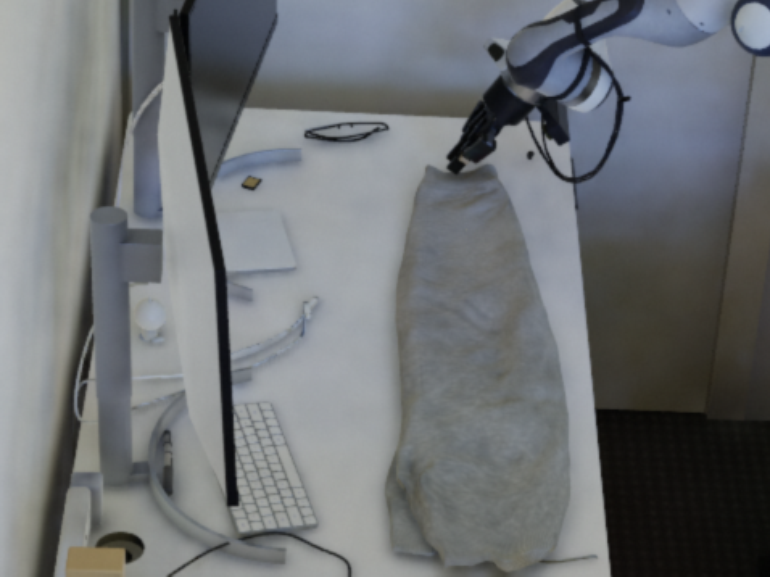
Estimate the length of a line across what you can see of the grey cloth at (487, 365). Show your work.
Actual size ≈ 23.9 cm
Opposite edges: (401, 382), (558, 353)
Apparent size = √((558 - 401)² + (382 - 353)²) = 160 px
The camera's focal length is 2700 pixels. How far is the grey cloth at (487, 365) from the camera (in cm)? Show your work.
Distance from the camera = focal length × actual size / apparent size = 2700 × 23.9 / 160 = 403.3 cm
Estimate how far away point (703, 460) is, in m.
5.059
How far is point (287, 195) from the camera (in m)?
4.308
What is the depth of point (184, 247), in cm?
333.2
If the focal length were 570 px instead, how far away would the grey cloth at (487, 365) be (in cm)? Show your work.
Distance from the camera = focal length × actual size / apparent size = 570 × 23.9 / 160 = 85.1 cm
